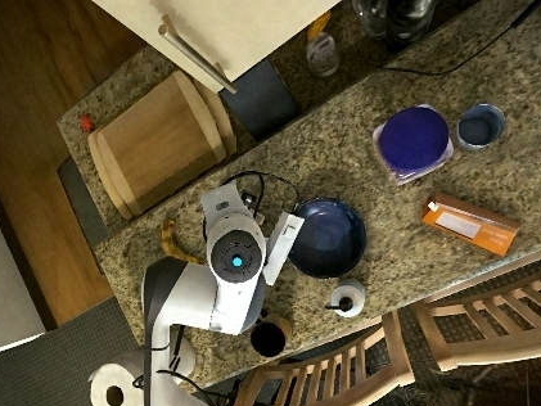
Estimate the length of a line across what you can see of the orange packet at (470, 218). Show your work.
Real size ≈ 7.2 cm
Opposite edges: (462, 238), (476, 205)
Size in the image = √((476 - 462)² + (238 - 205)²) = 36 px
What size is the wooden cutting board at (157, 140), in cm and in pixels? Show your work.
Real size ≈ 29.6 cm
Opposite edges: (133, 104), (187, 184)
Size in the image = √((187 - 133)² + (184 - 104)²) = 97 px
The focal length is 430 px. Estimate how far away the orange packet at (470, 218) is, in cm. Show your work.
Distance from the camera = focal length × real size / size in the image = 430 × 7.2 / 36 = 86.0 cm
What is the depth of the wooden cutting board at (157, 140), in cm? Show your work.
Distance from the camera = focal length × real size / size in the image = 430 × 29.6 / 97 = 131.2 cm
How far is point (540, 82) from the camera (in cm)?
83.2
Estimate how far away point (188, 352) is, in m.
1.130
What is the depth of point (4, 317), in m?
2.307
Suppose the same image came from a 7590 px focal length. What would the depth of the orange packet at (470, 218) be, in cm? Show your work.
Distance from the camera = focal length × real size / size in the image = 7590 × 7.2 / 36 = 1518.0 cm
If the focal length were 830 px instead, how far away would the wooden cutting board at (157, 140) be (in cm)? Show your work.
Distance from the camera = focal length × real size / size in the image = 830 × 29.6 / 97 = 253.3 cm
